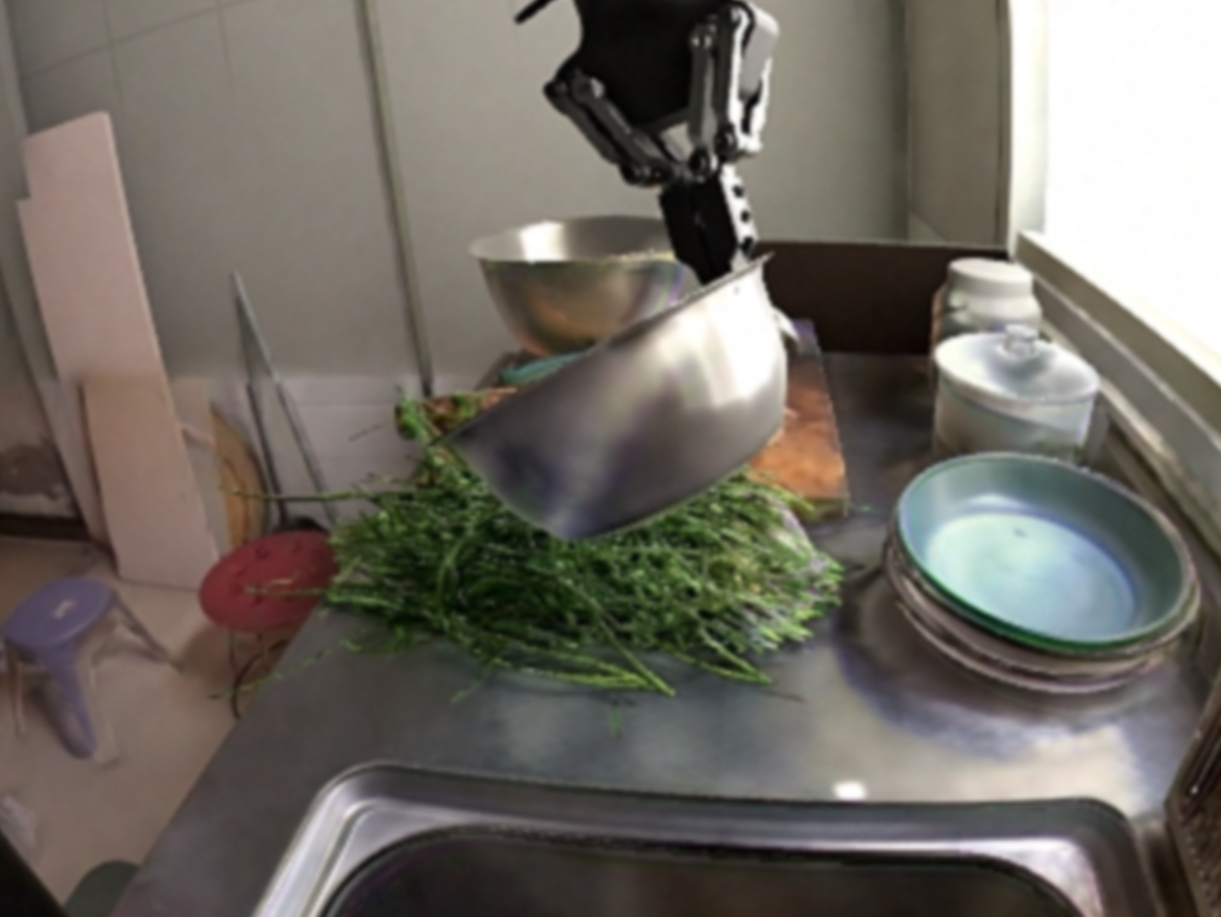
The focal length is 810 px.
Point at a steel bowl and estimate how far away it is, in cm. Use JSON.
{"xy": [697, 429], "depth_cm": 28.3}
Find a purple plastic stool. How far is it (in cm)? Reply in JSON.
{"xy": [65, 636], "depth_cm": 143.3}
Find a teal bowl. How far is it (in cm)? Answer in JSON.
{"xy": [991, 520], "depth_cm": 48.3}
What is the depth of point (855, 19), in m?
1.119
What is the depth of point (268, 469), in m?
1.838
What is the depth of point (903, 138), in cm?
119.9
